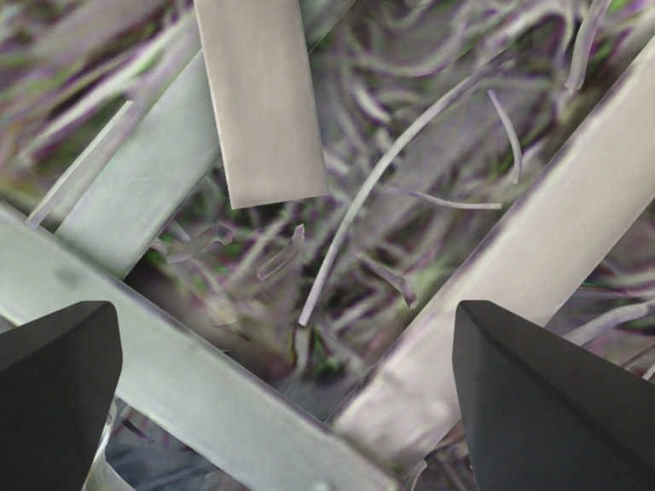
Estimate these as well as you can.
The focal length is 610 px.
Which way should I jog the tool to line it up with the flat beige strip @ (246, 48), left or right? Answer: Looks like left.
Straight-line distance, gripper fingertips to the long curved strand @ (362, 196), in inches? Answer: It measures 4 inches.
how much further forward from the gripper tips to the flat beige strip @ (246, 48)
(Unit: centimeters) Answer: Around 7 centimeters forward.
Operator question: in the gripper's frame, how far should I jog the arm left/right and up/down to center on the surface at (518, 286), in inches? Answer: It's 2 inches right and 1 inch down in the gripper's frame.
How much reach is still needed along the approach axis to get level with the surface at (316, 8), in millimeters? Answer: Roughly 88 millimeters ahead of the tips.
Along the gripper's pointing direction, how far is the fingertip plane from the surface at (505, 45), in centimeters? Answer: Close to 10 centimeters.
